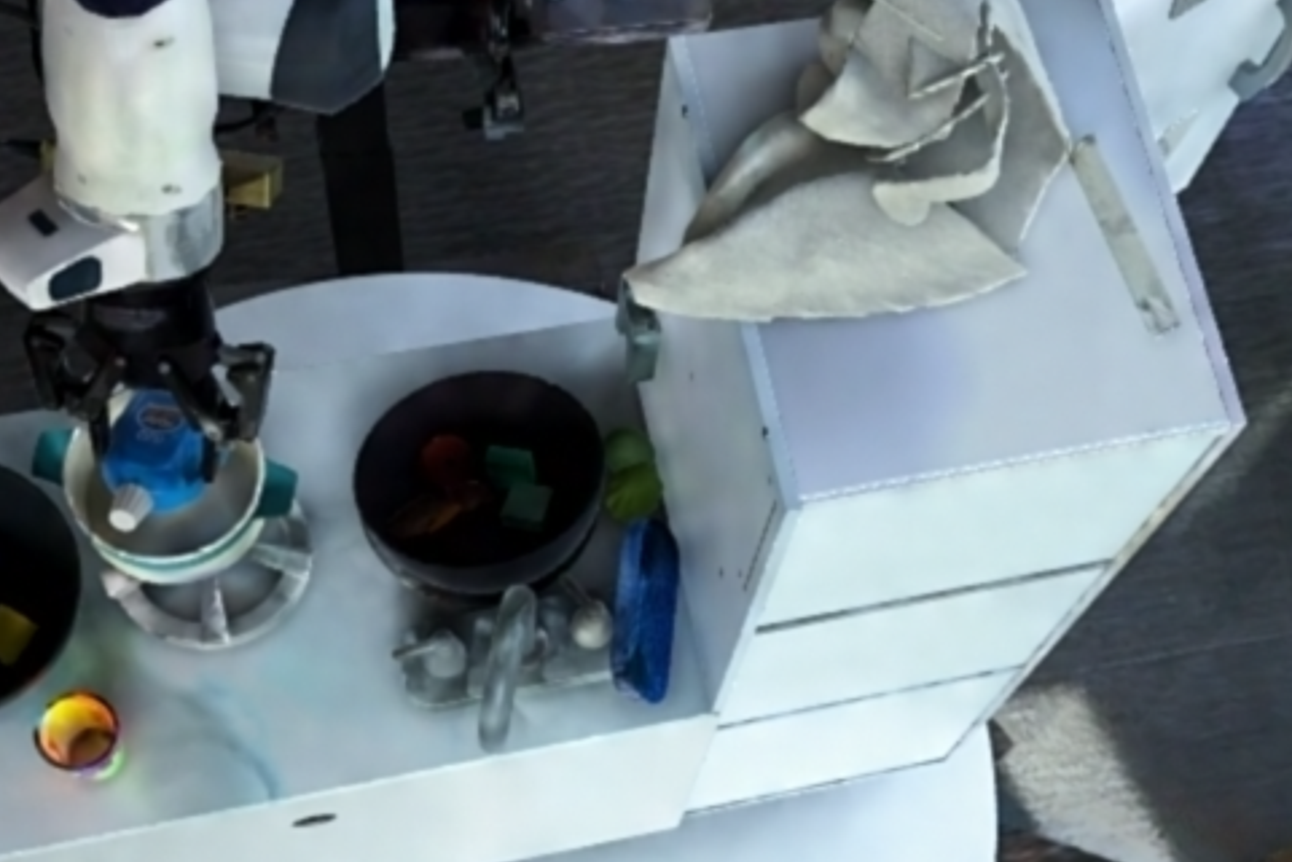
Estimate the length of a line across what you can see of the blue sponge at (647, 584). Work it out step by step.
True size ≈ 12.3 cm
Endpoints: (635, 702), (655, 518)
Size in the image = √((655 − 635)² + (702 − 518)²) = 185 px
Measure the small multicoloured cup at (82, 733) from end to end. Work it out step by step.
True size ≈ 5.8 cm
Endpoints: (38, 716), (123, 750)
Size in the image = √((123 − 38)² + (750 − 716)²) = 92 px
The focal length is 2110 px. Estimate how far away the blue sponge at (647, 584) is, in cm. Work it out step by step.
Depth = focal length × true size / size in the image = 2110 × 12.3 / 185 = 140.3 cm
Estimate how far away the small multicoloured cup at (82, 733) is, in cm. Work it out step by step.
Depth = focal length × true size / size in the image = 2110 × 5.8 / 92 = 133.0 cm
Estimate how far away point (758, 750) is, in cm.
162.6
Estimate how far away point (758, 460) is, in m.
1.115
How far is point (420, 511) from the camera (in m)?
1.436
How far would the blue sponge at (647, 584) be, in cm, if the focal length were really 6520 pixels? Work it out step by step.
Depth = focal length × true size / size in the image = 6520 × 12.3 / 185 = 433.5 cm
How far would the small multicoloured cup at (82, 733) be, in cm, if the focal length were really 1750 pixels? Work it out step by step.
Depth = focal length × true size / size in the image = 1750 × 5.8 / 92 = 110.3 cm
